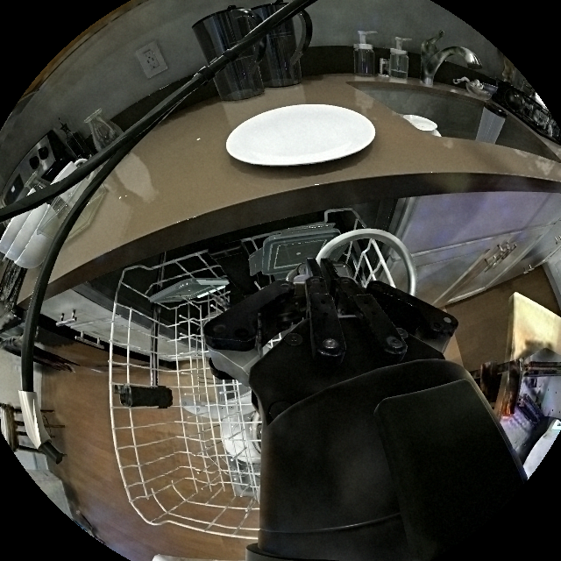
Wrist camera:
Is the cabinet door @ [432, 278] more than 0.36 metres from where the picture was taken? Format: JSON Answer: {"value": true}
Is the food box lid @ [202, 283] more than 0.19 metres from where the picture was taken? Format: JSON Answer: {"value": true}
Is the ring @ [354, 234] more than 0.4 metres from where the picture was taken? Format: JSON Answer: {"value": false}
